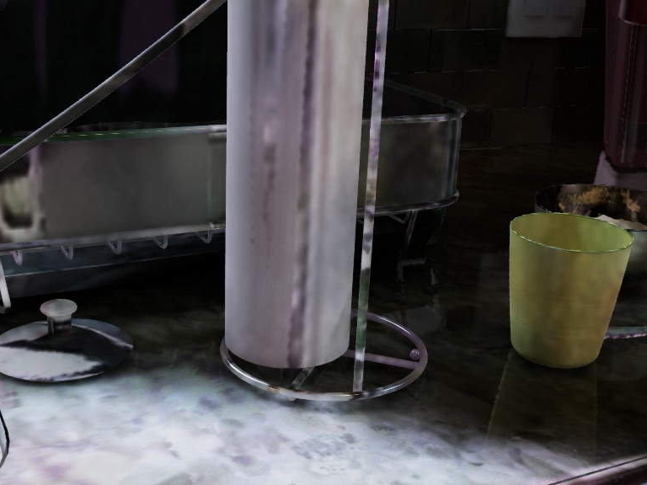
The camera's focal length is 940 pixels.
1. Camera-to-knobbed metal disc located at <98, 352> range?
~22.6 inches.
2. Can you tell how far the silver fork located at <628, 333> is from the camera?
~25.4 inches.
3. What's the straight distance from the paper towel holder located at <312, 145> over to pixel <195, 39>?
~14.3 inches.
4. Is the paper towel holder located at <312, 145> less than 50 inches out from the lens? Write 1 for yes and 0 for no.
1
5. What distance is the yellow green cup located at <560, 270> from the camera at?
~22.2 inches.
6. Looking at this photo, what's the depth of pixel <345, 354>?
~23.1 inches.
7. Depth of pixel <195, 39> from the viewer?
~33.1 inches.
